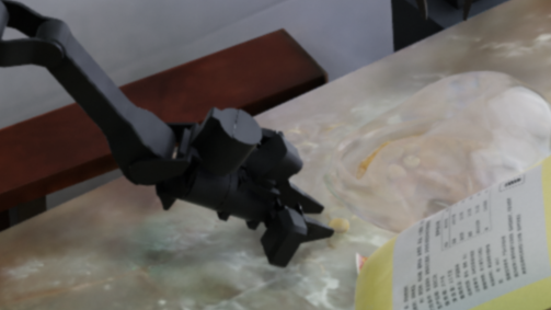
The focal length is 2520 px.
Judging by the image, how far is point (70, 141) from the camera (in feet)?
11.79

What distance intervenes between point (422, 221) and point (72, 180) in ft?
2.49

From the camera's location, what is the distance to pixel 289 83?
366.9cm

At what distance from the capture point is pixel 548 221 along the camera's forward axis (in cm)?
282.4

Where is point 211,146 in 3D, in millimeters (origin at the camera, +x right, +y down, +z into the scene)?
(-74, -10, 2951)

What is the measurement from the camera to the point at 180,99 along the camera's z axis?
3.66 m

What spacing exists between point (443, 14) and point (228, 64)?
0.40 meters

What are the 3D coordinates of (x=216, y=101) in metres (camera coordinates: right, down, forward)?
(-0.085, -0.077, 3.647)

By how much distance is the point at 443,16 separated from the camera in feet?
11.36

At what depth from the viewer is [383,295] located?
9.447ft

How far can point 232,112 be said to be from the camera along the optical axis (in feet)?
9.73

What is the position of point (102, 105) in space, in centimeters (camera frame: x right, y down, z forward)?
(-20.0, -5.7, 293.7)

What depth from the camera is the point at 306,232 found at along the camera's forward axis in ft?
9.78

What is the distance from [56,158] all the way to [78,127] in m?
0.07

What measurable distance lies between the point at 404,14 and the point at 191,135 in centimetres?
62.5

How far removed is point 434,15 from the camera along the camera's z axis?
346.6 centimetres
